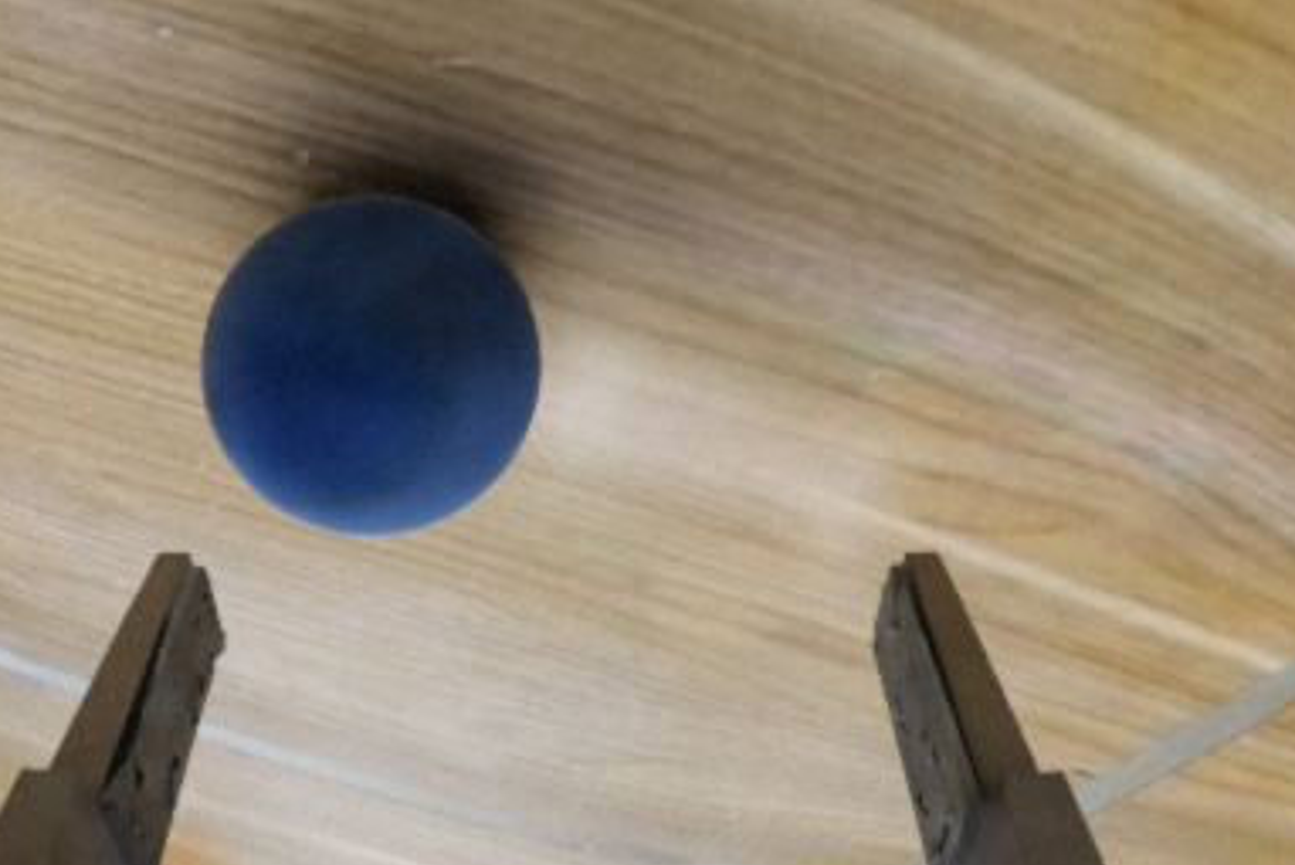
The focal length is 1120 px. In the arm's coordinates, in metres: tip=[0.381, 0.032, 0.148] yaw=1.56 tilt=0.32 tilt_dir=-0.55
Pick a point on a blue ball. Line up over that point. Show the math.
Blue ball: pixel (316, 327)
Where the gripper would land: (631, 210)
Error right in the image ~ -0.040 m
Error up in the image ~ 0.010 m, after correcting for the viewing angle (in raw pixels, the point is below the landing spot)
Image right, in the arm's axes = (cos(yaw), sin(yaw)) = (cos(1.56), sin(1.56)) = (0.011, 1.000)
Image up, in the arm's axes = (-sin(yaw), cos(yaw)) = (-1.000, 0.011)
Move = error right * image right + error up * image up = -0.040 * (0.011, 1.000) + 0.010 * (-1.000, 0.011) = (-0.010, -0.040) m
Target = tip + move = (0.381, 0.032) + (-0.010, -0.040) = (0.371, -0.008) m
Distance to move = sqrt((-0.010)**2 + (-0.040)**2) = 0.041 m
Lined up to begin with (within 0.02 m)? 0.041 >= 0.02, so no
